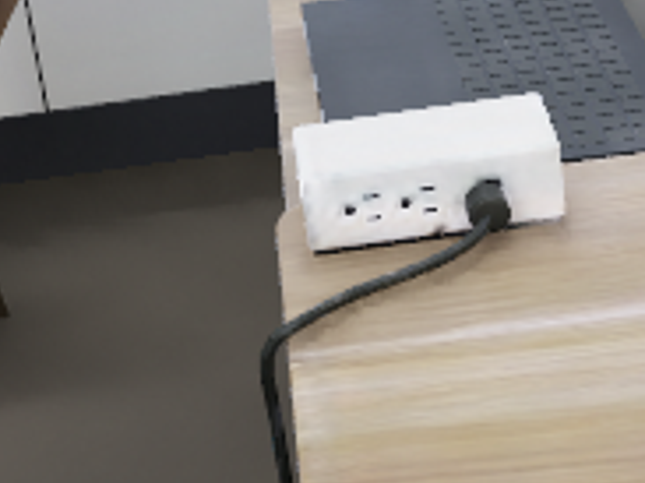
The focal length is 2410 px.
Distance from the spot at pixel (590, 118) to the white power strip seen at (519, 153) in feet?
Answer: Looks like 0.6 feet.
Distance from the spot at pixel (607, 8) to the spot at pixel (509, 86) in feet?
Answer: Looks like 0.4 feet.
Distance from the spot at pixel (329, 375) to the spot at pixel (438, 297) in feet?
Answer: Looks like 0.3 feet.
